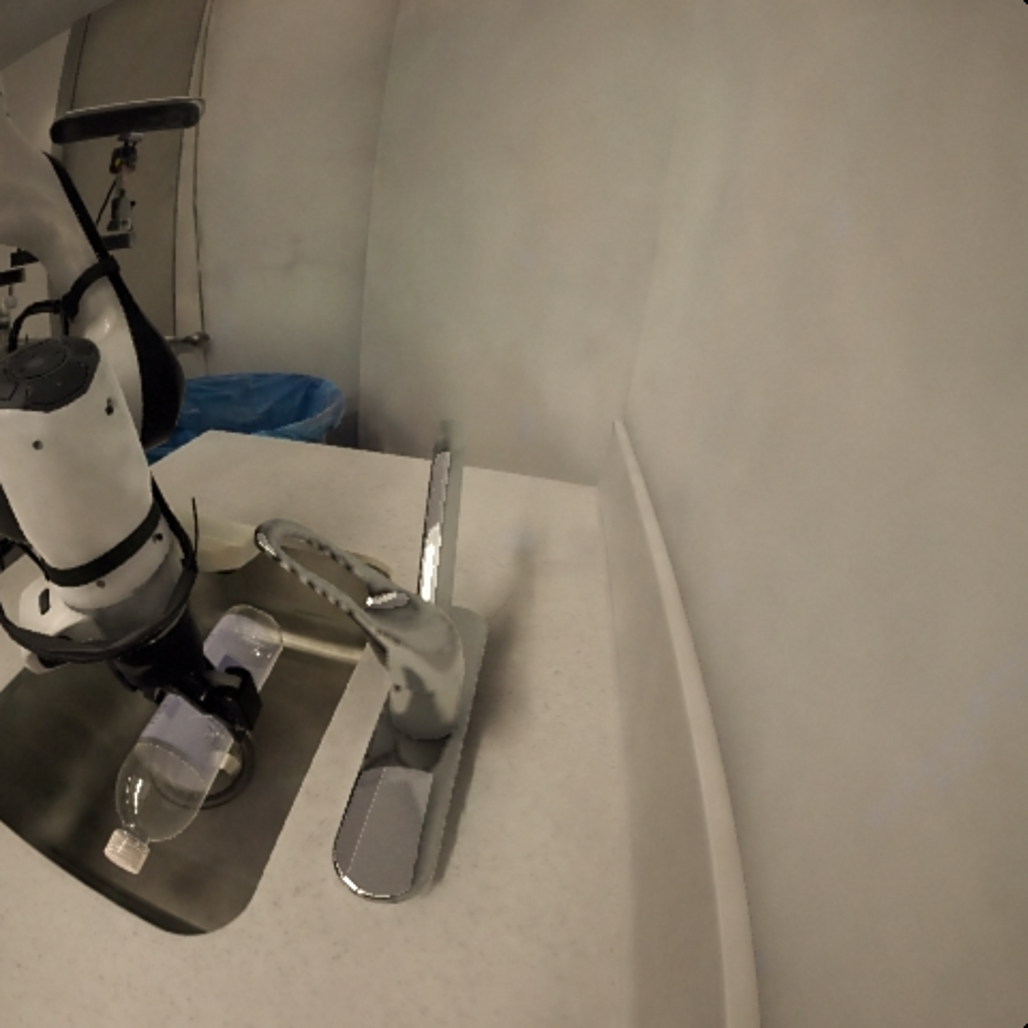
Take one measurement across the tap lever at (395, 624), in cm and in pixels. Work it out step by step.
Actual size ≈ 13.1 cm
Opposite edges: (291, 520), (458, 687)
Apparent size = √((458 - 291)² + (687 - 520)²) = 236 px
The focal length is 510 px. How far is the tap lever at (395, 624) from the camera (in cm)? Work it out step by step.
Depth = focal length × actual size / apparent size = 510 × 13.1 / 236 = 28.3 cm
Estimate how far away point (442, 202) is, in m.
0.856
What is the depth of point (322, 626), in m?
0.563
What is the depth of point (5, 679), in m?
0.261
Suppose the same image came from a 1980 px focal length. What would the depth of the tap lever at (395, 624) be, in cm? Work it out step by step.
Depth = focal length × actual size / apparent size = 1980 × 13.1 / 236 = 109.9 cm
